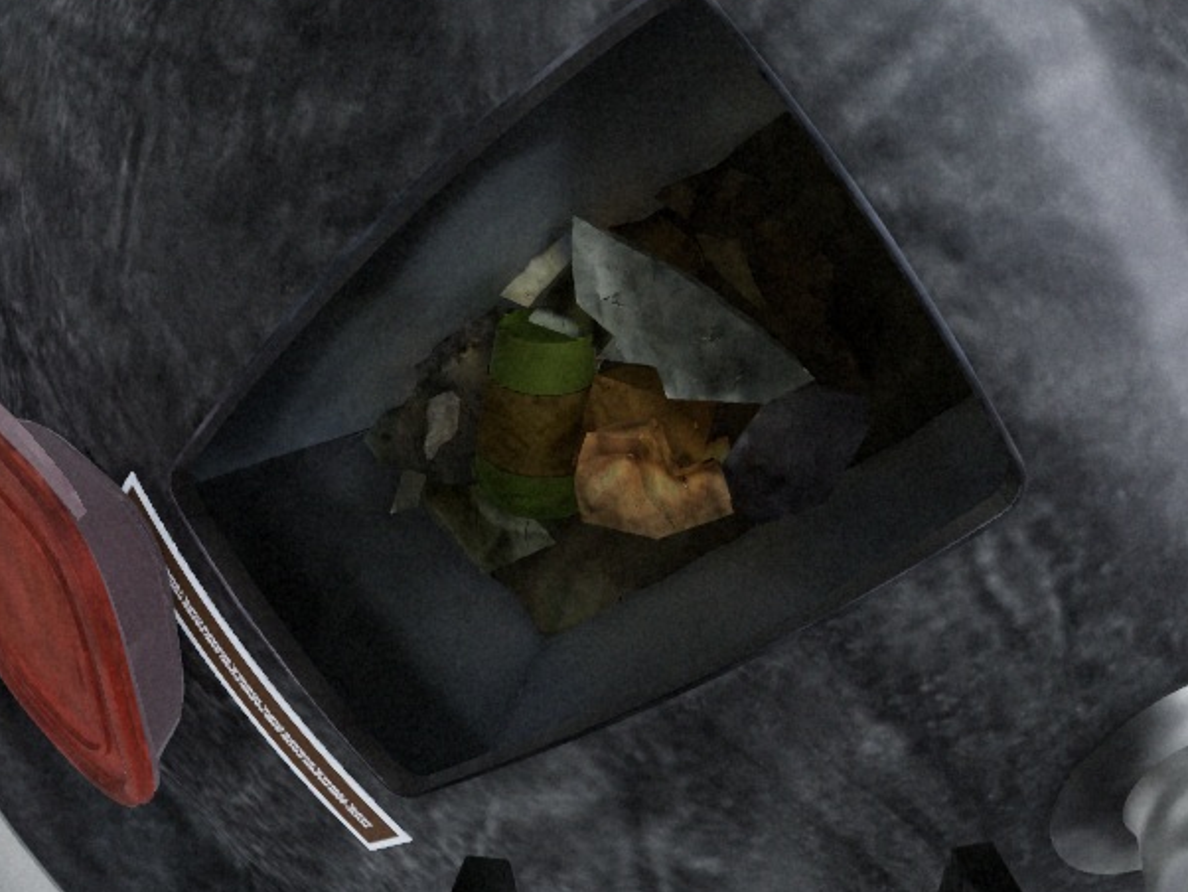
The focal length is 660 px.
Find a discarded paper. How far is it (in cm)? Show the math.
Pixel: (608, 269)
Edges: (574, 278), (784, 394)
Apparent span = √((784 - 574)² + (394 - 278)²) = 240 px
True span ≈ 11.9 cm
Distance from the camera = focal length × true span / apparent span = 660 × 11.9 / 240 = 32.7 cm
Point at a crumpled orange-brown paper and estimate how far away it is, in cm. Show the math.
Pixel: (618, 462)
Edges: (574, 483), (723, 474)
Apparent span = √((723 - 574)² + (483 - 474)²) = 149 px
True span ≈ 8.4 cm
Distance from the camera = focal length × true span / apparent span = 660 × 8.4 / 149 = 37.2 cm
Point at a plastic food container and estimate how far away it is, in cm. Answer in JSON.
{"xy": [66, 470], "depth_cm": 16.8}
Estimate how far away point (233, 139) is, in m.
0.15
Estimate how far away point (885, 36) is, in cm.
12.5
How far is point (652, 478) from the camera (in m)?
0.35
